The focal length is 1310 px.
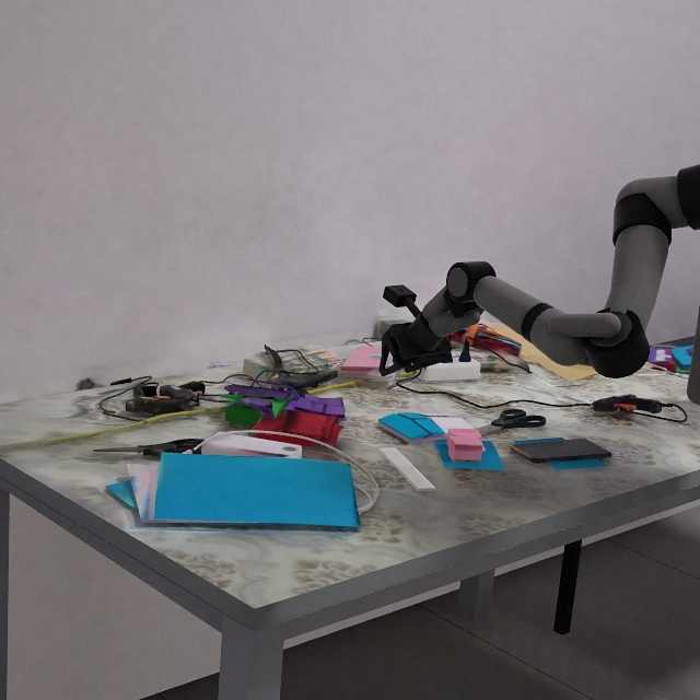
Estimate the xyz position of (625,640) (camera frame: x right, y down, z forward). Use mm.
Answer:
(691, 729, 3290)

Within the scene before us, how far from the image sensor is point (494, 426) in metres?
2.404

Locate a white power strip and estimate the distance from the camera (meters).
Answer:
[427, 372], 2.678 meters

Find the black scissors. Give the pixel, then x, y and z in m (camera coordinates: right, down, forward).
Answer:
[523, 419], at (0.325, 0.130, 2.454)

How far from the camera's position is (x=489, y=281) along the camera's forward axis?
203.7 centimetres

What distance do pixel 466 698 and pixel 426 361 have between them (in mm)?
1083

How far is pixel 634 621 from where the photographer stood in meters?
3.397

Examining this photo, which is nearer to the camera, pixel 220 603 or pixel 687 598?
pixel 220 603

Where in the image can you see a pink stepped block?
[465, 450]

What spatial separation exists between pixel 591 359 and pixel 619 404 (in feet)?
2.280

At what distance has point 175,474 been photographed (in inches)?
79.20

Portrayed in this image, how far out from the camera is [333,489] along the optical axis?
201.8 cm

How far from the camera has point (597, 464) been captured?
2275mm

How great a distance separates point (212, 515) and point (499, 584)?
1809 mm

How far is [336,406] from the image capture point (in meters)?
2.386

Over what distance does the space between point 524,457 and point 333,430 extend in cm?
33.7

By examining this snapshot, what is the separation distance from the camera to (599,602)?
349.4 centimetres

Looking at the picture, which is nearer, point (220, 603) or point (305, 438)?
point (220, 603)

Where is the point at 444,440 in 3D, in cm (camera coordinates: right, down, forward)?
(16.9, 16.1, 233.3)
